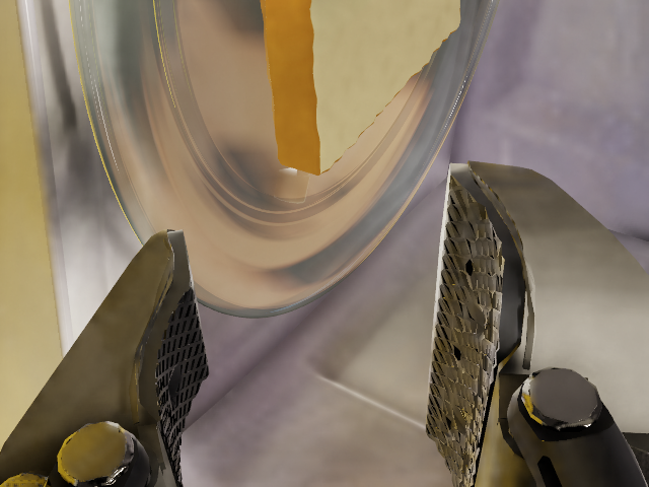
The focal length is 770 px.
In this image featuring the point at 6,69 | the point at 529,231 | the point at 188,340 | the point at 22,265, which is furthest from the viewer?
the point at 22,265

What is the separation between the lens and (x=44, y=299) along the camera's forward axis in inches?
6.53

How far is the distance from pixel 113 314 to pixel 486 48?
28.4 centimetres

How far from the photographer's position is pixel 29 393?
18.6 cm

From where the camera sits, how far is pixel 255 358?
253 millimetres

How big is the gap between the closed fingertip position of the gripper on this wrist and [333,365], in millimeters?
142

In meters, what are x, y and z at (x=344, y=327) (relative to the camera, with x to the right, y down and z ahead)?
(0.007, 0.030, 0.280)

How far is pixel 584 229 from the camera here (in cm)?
9.0

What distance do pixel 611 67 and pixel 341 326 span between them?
169mm

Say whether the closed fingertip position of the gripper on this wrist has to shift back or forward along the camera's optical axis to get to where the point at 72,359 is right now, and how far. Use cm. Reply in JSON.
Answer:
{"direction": "back", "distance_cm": 3.0}

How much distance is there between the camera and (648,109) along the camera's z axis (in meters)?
0.335

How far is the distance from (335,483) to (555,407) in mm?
149

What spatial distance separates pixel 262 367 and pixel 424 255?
10.7 centimetres

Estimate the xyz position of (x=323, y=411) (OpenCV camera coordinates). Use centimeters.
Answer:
(0.0, 5.2, 24.0)

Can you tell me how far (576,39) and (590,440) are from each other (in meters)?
0.297

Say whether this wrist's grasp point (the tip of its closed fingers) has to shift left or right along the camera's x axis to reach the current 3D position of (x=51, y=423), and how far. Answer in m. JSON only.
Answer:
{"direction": "left", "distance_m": 0.032}

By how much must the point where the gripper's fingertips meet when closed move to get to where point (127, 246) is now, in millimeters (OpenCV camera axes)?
(-44, 2, 49)

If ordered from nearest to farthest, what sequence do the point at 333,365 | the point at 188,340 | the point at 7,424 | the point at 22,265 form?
the point at 188,340 < the point at 22,265 < the point at 7,424 < the point at 333,365

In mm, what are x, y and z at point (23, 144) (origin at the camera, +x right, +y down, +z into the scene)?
(-57, -19, 147)

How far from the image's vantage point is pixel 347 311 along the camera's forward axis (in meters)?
0.285

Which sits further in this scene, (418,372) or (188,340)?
(418,372)

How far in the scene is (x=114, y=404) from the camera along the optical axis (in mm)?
97

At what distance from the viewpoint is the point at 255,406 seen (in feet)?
0.787

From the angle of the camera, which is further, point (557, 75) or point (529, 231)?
point (557, 75)

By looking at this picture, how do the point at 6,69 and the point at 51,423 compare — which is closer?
the point at 51,423

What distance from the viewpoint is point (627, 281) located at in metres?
0.086

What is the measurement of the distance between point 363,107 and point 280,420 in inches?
3.83
